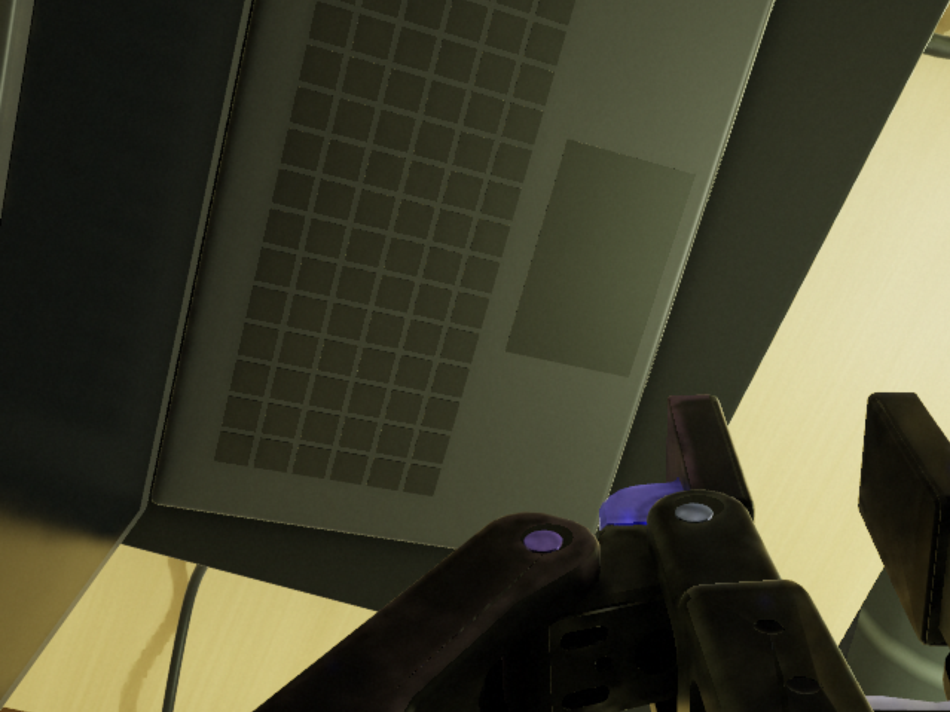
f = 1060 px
**which way to nudge the arm for the spot at [321, 198], left or right
(a) right
(b) left**
(b) left

**You're trying to reach the spot at [540, 162]. Move left or right?
(a) right
(b) left**
(b) left

**Is the gap between the fingertips and the spot at [689, 2] smaller than 80 centimetres?
(a) Yes
(b) No**
(a) Yes

